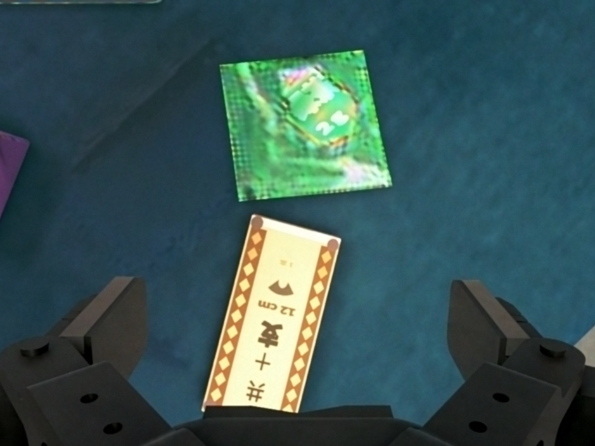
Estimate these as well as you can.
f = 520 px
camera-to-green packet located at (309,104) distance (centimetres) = 32.7
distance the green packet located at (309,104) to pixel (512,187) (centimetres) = 14.5
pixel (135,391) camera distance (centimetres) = 8.2
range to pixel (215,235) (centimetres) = 33.3
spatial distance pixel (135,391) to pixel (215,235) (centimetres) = 25.3
